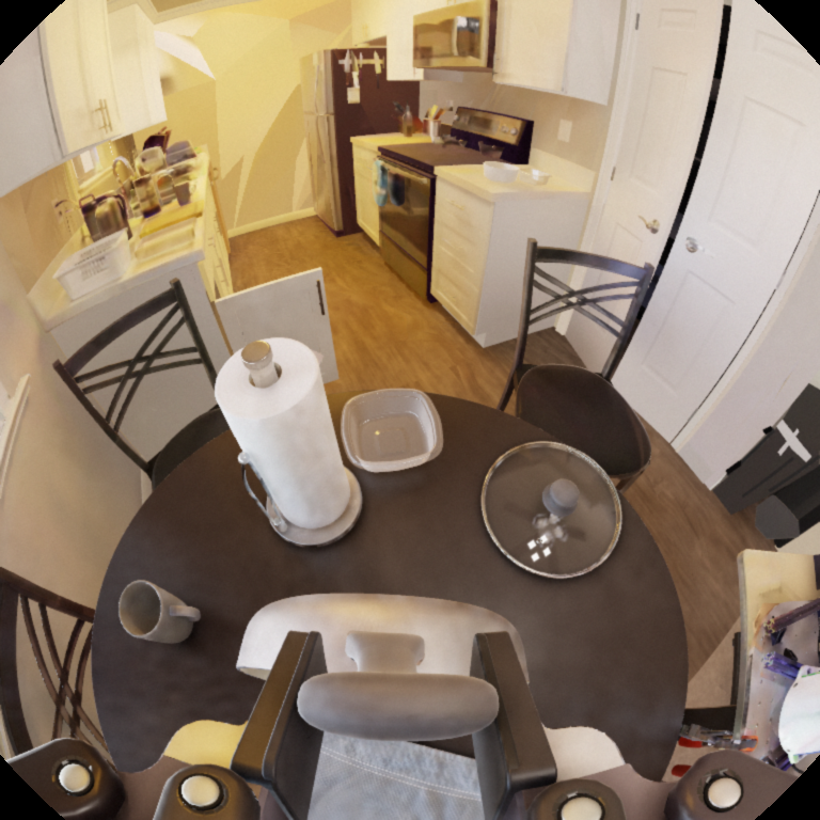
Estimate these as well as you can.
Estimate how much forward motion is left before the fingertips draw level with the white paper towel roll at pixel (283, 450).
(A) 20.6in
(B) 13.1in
(B)

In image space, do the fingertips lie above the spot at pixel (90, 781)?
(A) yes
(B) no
(A)

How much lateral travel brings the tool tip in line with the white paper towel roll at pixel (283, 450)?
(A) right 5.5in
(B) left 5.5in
(B)

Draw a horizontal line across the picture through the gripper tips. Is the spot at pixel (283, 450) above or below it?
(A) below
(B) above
(B)

